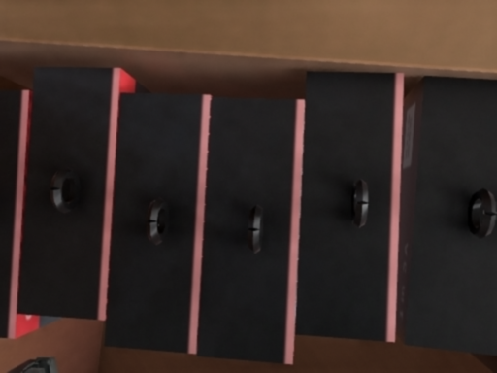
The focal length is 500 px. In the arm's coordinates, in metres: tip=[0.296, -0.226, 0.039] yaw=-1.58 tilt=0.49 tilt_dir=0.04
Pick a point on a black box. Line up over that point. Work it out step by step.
Black box: pixel (171, 216)
Going straight down, the gripper lands at: (290, 333)
Gap right in the picture ≈ -0.035 m
Gap up in the picture ≈ 0.033 m
Picture right, in the arm's axes = (cos(yaw), sin(yaw)) = (cos(-1.58), sin(-1.58)) = (-0.009, -1.000)
Picture up, in the arm's axes = (-sin(yaw), cos(yaw)) = (1.000, -0.009)
Move = gap right * picture right + gap up * picture up = -0.035 * (-0.009, -1.000) + 0.033 * (1.000, -0.009) = (0.033, 0.035) m
Target = tip + move = (0.296, -0.226) + (0.033, 0.035) = (0.329, -0.191) m
Length of the move = sqrt(0.033^2 + 0.035^2) = 0.048 m
Lined up already (within 0.02 m)? 0.048 >= 0.02, so no
